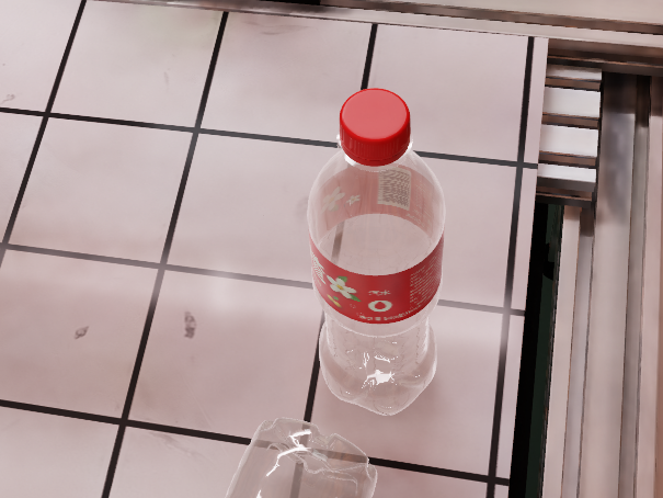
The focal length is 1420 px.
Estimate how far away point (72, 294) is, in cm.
83.8
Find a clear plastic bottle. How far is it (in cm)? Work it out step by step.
Location: (380, 332)
Edges: (311, 271), (442, 273)
Size in the image = √((442 − 311)² + (273 − 271)²) = 131 px
True size ≈ 6.2 cm
Depth = focal length × true size ÷ size in the image = 1420 × 6.2 ÷ 131 = 67.2 cm
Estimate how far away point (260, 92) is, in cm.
90.9
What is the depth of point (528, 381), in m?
0.856
